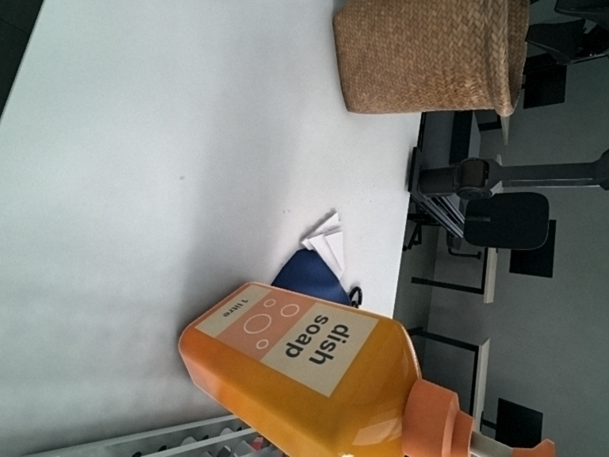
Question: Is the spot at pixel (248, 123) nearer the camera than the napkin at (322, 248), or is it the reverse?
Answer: spot at pixel (248, 123)

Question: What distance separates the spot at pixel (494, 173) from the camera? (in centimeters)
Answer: 70.9

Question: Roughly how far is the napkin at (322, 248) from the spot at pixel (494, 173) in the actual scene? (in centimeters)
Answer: 52.4

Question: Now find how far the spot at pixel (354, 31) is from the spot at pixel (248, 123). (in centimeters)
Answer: 24.6

